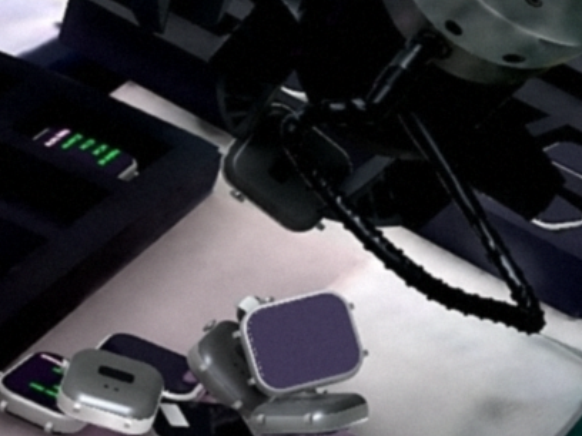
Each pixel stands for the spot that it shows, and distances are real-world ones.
* **the spot at (418, 371)–the spot at (167, 359) distance:** 0.13 m.
* **the spot at (571, 87) distance to camera:** 1.66 m.
* **depth of the spot at (355, 332):** 1.26 m.
* **nearer item, the spot at (167, 359) vs the spot at (218, 177):** The spot at (167, 359).
